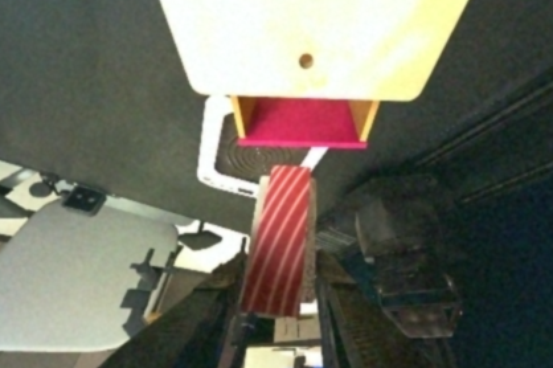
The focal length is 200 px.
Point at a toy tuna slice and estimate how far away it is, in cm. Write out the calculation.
Location: (267, 278)
Opposite edges: (270, 313), (283, 165)
Size in the image = √((283 - 270)² + (313 - 165)²) = 149 px
Physical size ≈ 7.3 cm
Distance from the camera = focal length · physical size / size in the image = 200 · 7.3 / 149 = 9.8 cm
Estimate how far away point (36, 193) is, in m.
0.35
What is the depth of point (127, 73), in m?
0.23
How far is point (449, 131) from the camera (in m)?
0.29
